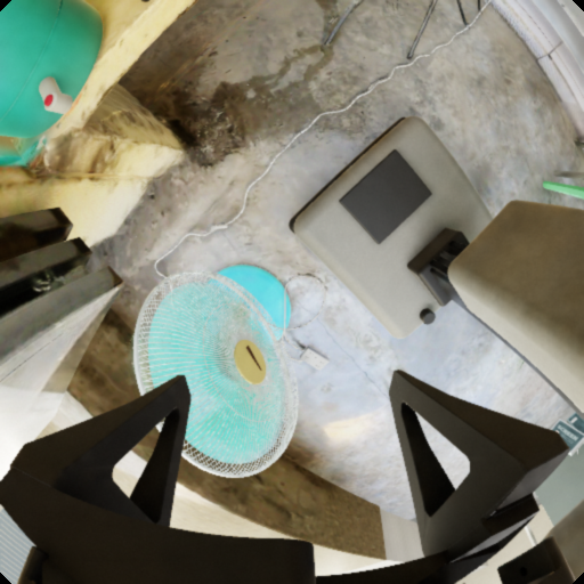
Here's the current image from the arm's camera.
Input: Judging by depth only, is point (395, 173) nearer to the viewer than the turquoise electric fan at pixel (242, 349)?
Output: No
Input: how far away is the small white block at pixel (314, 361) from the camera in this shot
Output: ~100.1 centimeters
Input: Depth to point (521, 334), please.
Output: ~19.3 centimeters
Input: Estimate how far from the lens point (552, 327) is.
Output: ~15.0 centimeters
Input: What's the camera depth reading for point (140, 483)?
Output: ~7.7 centimeters
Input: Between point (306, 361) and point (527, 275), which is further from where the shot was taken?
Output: Point (306, 361)
